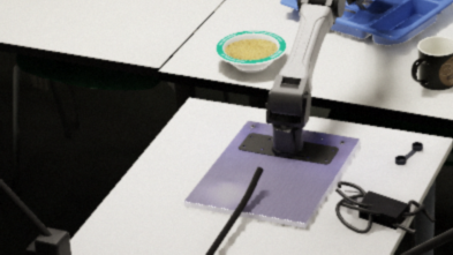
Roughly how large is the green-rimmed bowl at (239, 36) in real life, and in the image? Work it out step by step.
Real size ~ 16.2 cm
Edge pixels: (214, 51), (285, 51)
Apparent size = 285 - 214 = 71 px
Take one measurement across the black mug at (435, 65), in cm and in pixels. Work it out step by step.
Real size ~ 12.4 cm
Edge pixels: (435, 37), (435, 90)
Apparent size = 90 - 37 = 53 px
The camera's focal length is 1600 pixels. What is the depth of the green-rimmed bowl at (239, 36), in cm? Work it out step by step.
Distance from the camera = focal length * real size / apparent size = 1600 * 16.2 / 71 = 365.1 cm
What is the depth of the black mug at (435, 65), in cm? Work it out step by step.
Distance from the camera = focal length * real size / apparent size = 1600 * 12.4 / 53 = 374.3 cm
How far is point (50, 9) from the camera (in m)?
3.951
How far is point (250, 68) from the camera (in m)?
3.611
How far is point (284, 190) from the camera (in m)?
3.133
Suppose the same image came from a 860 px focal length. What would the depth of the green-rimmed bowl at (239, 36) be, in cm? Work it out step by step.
Distance from the camera = focal length * real size / apparent size = 860 * 16.2 / 71 = 196.2 cm
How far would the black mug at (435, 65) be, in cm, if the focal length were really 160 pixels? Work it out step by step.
Distance from the camera = focal length * real size / apparent size = 160 * 12.4 / 53 = 37.4 cm
